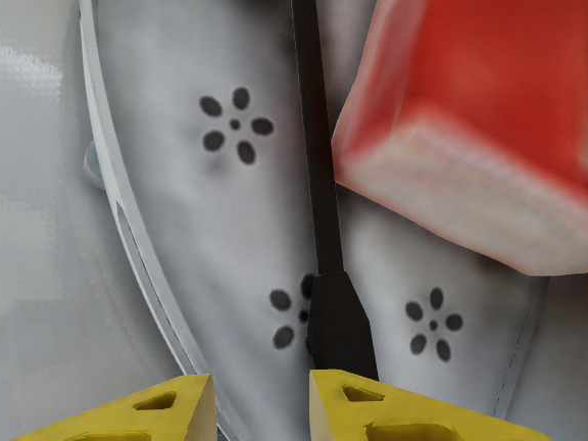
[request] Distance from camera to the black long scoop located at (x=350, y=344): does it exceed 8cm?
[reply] yes
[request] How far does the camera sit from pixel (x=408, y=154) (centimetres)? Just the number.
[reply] 14
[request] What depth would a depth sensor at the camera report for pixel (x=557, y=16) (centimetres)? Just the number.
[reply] 17
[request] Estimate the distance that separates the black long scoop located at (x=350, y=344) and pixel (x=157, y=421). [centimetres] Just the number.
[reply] 10
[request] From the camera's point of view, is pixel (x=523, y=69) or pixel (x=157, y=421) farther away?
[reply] pixel (x=523, y=69)
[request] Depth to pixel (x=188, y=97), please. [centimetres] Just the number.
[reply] 16
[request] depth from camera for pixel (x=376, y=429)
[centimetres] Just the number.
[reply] 7
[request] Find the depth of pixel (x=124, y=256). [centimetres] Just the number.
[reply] 16
